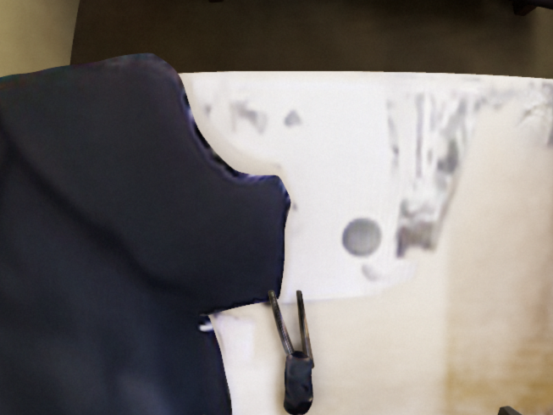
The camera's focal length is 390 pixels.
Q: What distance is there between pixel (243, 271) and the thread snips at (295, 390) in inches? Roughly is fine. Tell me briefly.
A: My estimate is 3 in.
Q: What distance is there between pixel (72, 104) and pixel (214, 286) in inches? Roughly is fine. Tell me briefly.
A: My estimate is 5 in.
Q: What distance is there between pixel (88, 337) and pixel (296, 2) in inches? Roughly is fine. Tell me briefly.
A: My estimate is 37 in.
